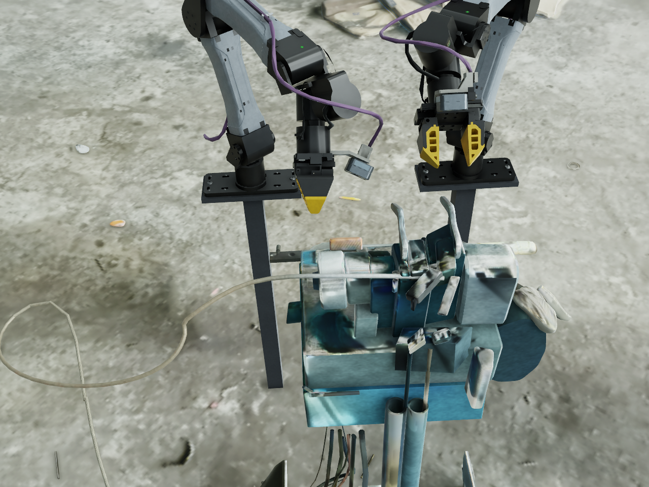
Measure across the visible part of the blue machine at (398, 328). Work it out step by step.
True size ≈ 38.4 cm
Edges: (306, 422), (483, 244)
Apparent size = sqrt((483 - 306)^2 + (422 - 244)^2) = 251 px
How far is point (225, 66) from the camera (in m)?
1.313
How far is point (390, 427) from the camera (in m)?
1.049
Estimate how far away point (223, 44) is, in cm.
129.6
